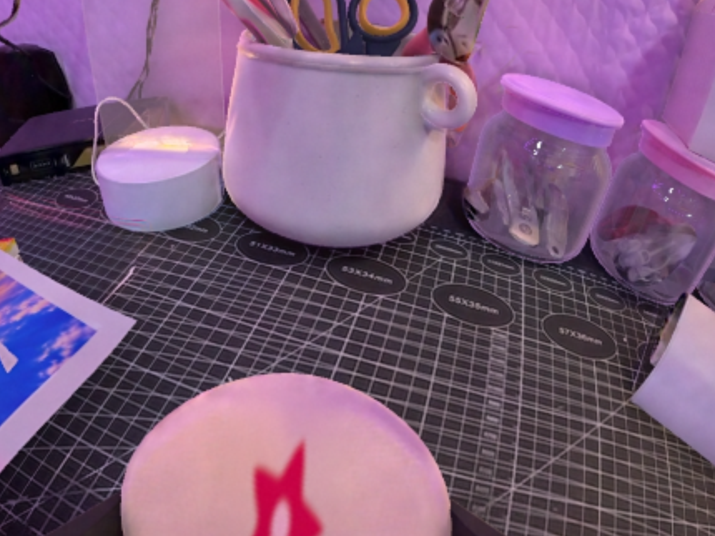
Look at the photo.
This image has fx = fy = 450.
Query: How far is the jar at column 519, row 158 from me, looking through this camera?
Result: It's 28.4cm away.
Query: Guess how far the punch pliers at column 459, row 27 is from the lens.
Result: It's roughly 21.1cm from the lens.
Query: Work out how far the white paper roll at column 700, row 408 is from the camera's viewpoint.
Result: I'd estimate 19.9cm.
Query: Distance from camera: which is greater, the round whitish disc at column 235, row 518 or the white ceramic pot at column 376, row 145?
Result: I think the white ceramic pot.
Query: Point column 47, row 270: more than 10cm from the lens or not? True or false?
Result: true
